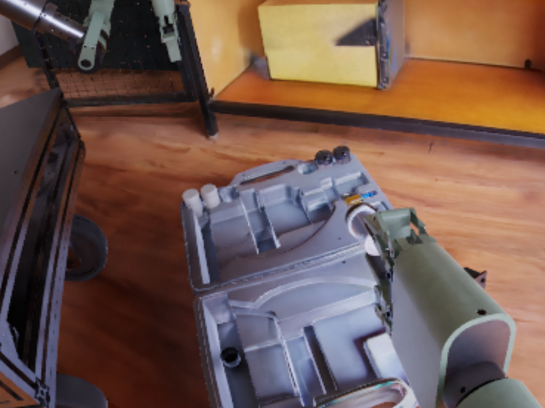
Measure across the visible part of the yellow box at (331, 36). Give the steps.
Real size ≈ 37.3 cm
Edge pixels: (262, 36), (404, 36)
Size in the image = 404 - 262 = 142 px
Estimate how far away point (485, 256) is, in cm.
75.3
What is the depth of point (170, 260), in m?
0.833
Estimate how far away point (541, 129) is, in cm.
86.9
